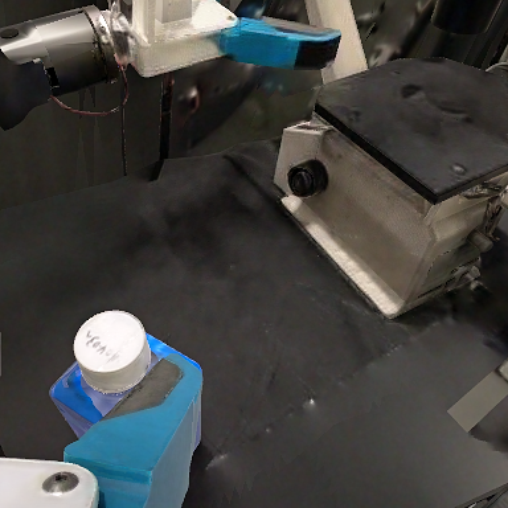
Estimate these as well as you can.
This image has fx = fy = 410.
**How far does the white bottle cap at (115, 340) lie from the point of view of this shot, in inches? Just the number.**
9

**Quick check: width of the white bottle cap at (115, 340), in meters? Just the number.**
0.04

